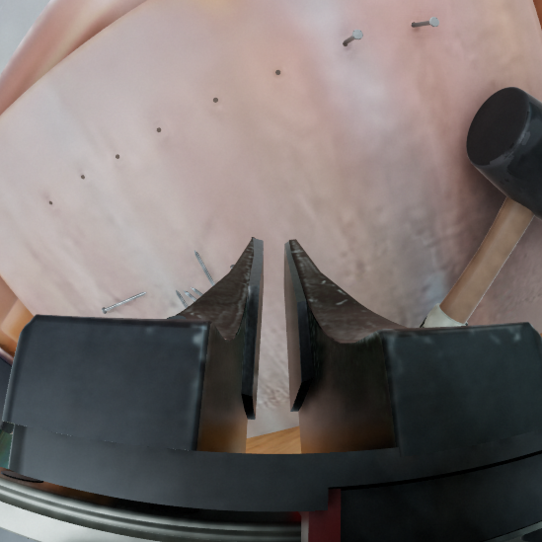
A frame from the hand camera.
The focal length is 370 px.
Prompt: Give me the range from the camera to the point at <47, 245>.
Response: 211 mm

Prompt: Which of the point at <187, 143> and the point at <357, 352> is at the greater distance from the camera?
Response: the point at <187, 143>

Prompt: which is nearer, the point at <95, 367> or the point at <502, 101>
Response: the point at <95, 367>

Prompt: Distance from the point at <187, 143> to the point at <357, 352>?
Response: 165 mm

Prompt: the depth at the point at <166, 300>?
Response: 234 mm

